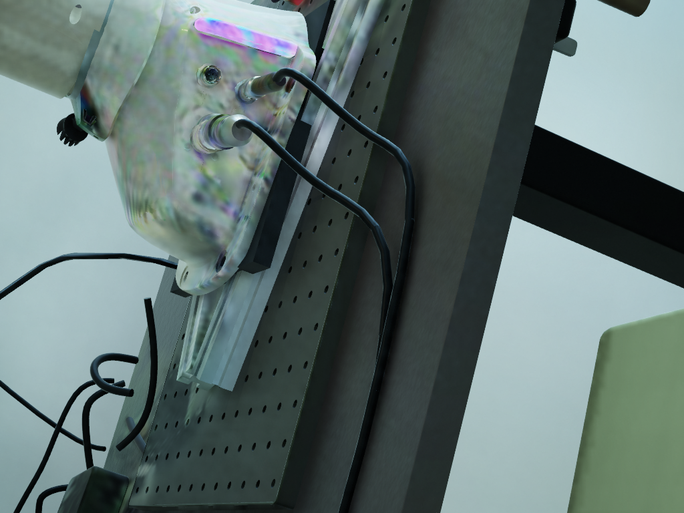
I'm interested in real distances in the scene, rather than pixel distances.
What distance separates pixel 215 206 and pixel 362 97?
127mm

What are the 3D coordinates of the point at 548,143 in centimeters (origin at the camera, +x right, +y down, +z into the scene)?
(16.1, -8.8, 116.1)

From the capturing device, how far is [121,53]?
3.350 feet

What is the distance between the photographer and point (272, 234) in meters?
1.014

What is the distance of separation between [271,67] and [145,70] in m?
0.089

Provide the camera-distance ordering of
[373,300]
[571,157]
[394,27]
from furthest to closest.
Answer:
1. [571,157]
2. [394,27]
3. [373,300]

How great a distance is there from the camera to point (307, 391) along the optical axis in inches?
36.12

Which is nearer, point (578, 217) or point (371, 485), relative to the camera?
point (371, 485)

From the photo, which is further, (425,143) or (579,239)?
(579,239)

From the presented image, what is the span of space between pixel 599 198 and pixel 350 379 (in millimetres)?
361

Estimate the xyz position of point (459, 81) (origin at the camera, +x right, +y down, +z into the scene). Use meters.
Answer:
(0.071, -0.106, 0.907)

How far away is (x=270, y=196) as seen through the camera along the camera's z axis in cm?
102.0

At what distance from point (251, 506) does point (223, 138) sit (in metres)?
0.238

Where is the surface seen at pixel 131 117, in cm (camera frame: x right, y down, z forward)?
(-14.5, -9.5, 102.9)

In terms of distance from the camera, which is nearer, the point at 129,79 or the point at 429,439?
the point at 429,439

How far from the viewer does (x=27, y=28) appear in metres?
1.007

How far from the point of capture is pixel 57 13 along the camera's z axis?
3.308 feet

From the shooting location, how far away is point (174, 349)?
1206 mm

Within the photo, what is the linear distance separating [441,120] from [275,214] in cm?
16.0

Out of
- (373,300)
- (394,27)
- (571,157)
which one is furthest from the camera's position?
(571,157)

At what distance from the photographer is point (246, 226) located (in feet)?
3.352

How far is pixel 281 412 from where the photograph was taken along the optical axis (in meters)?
0.942

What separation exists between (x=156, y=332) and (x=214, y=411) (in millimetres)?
276
